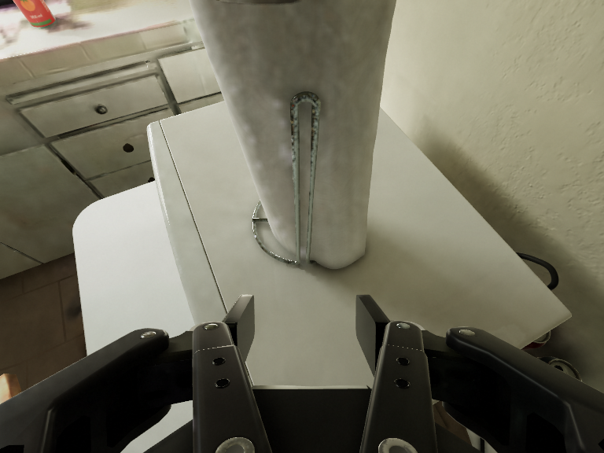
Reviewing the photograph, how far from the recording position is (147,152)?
117.3 centimetres

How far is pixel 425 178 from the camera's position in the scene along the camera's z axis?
16.54 inches

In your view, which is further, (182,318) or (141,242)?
(141,242)

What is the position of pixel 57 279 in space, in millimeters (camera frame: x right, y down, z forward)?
(-1231, 267, 1446)

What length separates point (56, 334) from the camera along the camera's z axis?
1317mm

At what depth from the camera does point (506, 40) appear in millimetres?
399

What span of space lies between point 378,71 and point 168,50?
1019 mm

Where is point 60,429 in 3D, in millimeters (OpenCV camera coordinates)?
(-52, 43, 62)

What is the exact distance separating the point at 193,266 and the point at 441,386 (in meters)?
0.32

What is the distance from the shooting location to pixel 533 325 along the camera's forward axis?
0.32 metres

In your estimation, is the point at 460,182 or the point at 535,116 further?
the point at 460,182

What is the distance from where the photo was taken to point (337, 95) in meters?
0.15

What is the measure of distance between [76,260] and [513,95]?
0.93 m

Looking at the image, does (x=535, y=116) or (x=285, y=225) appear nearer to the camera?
(x=285, y=225)

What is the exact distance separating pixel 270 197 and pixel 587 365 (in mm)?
614

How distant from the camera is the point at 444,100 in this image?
529mm

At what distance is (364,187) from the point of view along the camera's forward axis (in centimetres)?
25.0

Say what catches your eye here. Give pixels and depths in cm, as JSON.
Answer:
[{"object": "paper towel roll", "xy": [257, 47], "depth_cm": 12.9}, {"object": "can", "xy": [33, 7], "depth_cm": 78.1}]
